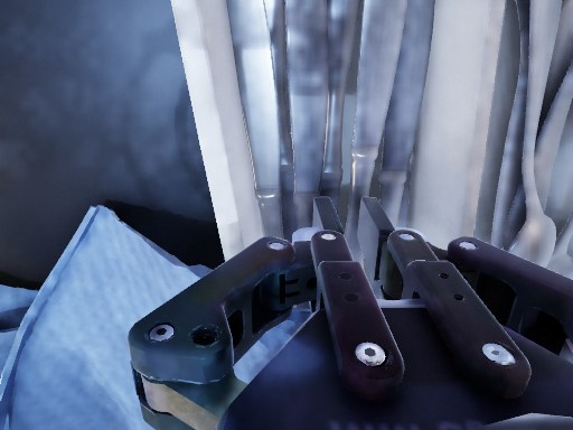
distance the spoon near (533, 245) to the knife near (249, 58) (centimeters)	15.2
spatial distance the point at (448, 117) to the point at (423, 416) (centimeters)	11.5
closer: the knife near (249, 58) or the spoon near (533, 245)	knife
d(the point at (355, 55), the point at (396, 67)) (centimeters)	1.8
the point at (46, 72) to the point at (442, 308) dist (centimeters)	18.1
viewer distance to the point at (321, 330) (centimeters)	8.8
